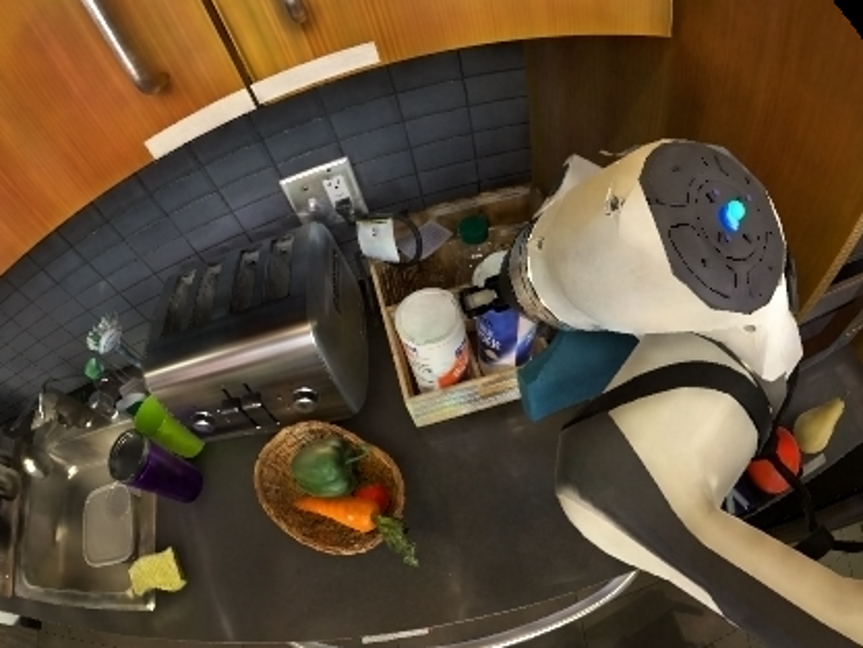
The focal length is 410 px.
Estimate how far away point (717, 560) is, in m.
0.11
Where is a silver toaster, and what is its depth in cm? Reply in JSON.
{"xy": [268, 315], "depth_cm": 48.4}
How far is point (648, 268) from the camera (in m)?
0.12
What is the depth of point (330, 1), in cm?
15.6
